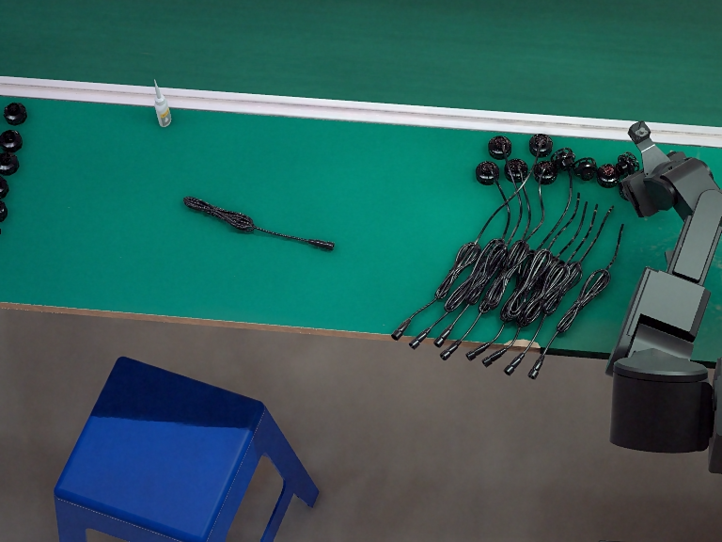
Query: What's the spatial distance between pixel (377, 299) and the stool located at (193, 479)? A rough figure will do.
Result: Around 0.5 m
Query: Find which of pixel (702, 342) and pixel (388, 470) lies farther from the camera.
Result: Pixel (388, 470)
Query: Which is nearer in depth, pixel (545, 404) or pixel (133, 293)?
Result: Pixel (133, 293)
Query: Camera distance of the stool located at (193, 479)? A rough figure will do.
Result: Around 3.4 m
Query: Depth reading at pixel (299, 60)? A rough figure will do.
Result: Around 3.5 m
Query: Between pixel (388, 470) and pixel (702, 342), what's the distance? A rough figure will do.
Result: Around 0.9 m
